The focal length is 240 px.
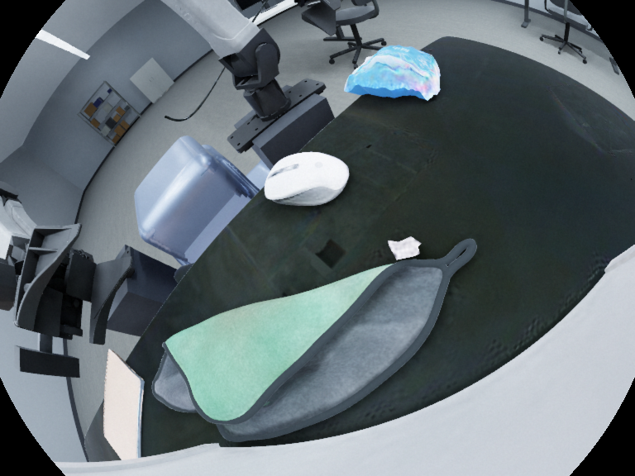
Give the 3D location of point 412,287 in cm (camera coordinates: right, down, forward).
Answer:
(7.6, 4.0, 18.0)

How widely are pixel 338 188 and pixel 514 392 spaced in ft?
0.728

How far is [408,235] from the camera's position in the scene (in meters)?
0.204

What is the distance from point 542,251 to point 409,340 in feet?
0.486

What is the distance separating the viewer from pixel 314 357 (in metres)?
0.173

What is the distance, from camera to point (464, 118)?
0.234m

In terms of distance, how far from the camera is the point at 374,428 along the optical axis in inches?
4.47

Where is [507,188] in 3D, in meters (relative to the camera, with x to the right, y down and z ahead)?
(0.190, -0.050, 0.183)

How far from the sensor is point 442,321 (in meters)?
0.164

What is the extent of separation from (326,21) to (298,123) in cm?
20.5

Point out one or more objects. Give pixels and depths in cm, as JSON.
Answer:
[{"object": "blue tissue pack", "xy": [407, 75], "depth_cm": 25.7}, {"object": "white computer mouse", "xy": [326, 178], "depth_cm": 23.1}]

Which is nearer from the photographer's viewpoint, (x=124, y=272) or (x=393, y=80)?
(x=124, y=272)

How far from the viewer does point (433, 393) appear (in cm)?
14.1

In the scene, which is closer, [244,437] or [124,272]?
[244,437]

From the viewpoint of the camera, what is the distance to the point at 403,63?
260 millimetres

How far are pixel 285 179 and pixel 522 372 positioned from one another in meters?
0.252

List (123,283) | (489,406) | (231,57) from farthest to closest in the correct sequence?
(123,283), (231,57), (489,406)

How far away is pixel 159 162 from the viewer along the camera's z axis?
0.438 metres
